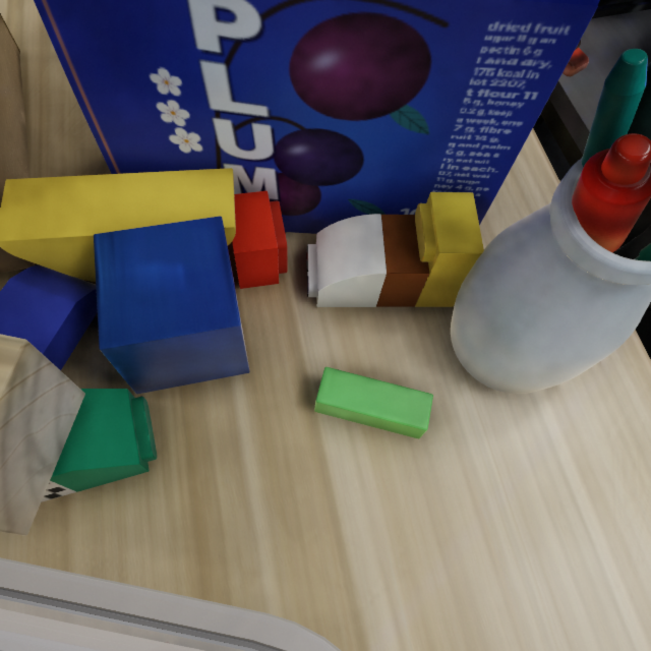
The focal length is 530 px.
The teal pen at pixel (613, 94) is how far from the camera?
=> Its depth is about 5.6 inches.
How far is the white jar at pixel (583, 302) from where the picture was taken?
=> Maybe 7.0 inches.
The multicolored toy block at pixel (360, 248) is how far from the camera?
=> Looks like 9.4 inches.
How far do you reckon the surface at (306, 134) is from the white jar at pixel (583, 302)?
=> Straight line: 4.9 inches.
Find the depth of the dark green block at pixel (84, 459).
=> The camera is 7.6 inches from the dark green block at pixel (84, 459).
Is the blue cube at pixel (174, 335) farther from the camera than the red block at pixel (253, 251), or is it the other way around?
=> The red block.
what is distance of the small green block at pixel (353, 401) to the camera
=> 8.8 inches, roughly.
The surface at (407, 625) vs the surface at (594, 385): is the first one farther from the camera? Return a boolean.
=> false
